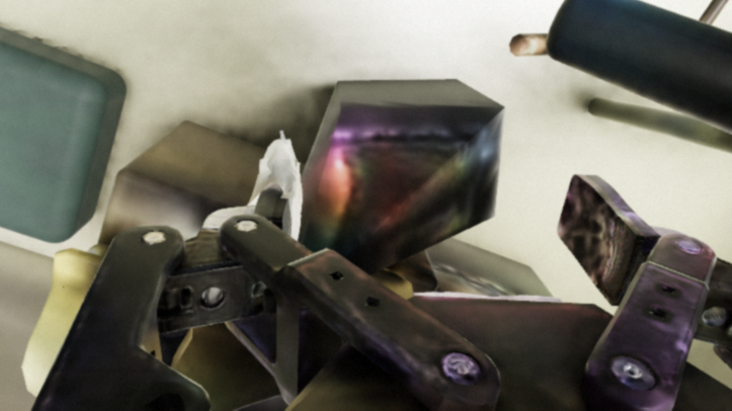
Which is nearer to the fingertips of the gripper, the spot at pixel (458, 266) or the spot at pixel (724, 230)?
Go with the spot at pixel (458, 266).
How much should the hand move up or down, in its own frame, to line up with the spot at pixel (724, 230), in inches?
Go 3.3 inches down.
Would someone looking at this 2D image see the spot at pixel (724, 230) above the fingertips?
No.
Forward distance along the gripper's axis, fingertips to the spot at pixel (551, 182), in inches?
Approximately 3.7 inches.
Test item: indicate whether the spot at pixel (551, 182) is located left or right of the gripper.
Right, I think.
